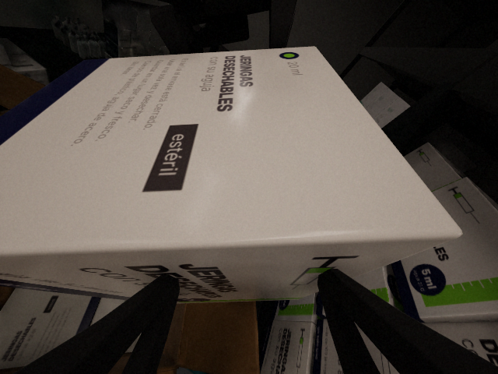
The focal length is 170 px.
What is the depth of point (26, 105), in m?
0.09
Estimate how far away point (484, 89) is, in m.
0.29
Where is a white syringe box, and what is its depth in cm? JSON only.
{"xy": [261, 160], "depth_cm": 6.1}
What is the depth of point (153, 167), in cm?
6.1
